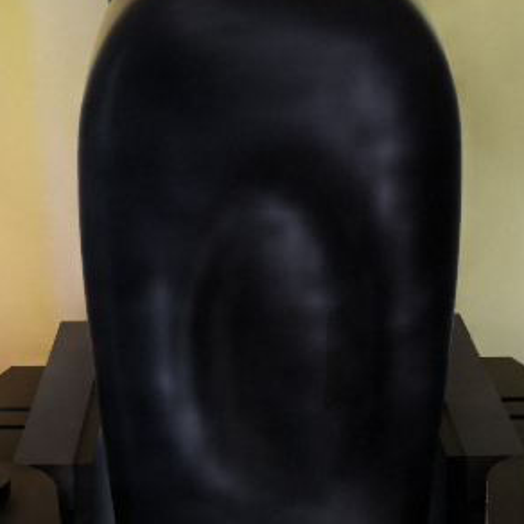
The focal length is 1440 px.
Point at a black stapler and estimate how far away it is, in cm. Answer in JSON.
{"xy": [320, 390], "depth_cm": 11.0}
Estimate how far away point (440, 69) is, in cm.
9.9
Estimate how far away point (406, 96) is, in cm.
9.8
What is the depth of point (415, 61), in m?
0.097
